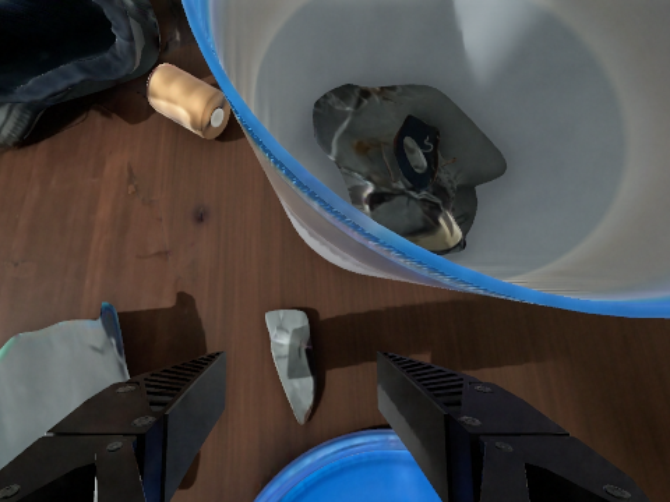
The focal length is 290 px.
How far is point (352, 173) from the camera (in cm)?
18.0
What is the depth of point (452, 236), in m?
0.16
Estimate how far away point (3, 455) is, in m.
0.15
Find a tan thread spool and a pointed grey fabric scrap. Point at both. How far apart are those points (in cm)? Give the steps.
Tan thread spool: pixel (184, 103), depth: about 18.6 cm
Pointed grey fabric scrap: pixel (300, 378), depth: about 16.7 cm
Offset in the image plane: about 18.6 cm
Depth offset = 18.6 - 16.7 = 1.9 cm
Total distance = sqrt(offset in the image plane^2 + depth offset^2) = sqrt(18.6^2 + 1.9^2) = 18.7 cm
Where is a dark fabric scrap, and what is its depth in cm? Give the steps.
Pixel: (429, 147)
Edges: (393, 150), (438, 154)
Span in pixels = sqrt((438 - 393)^2 + (154 - 150)^2) = 45 px
Real span: about 2.6 cm
Depth = focal length * real span / span in pixels = 290 * 2.6 / 45 = 16.8 cm
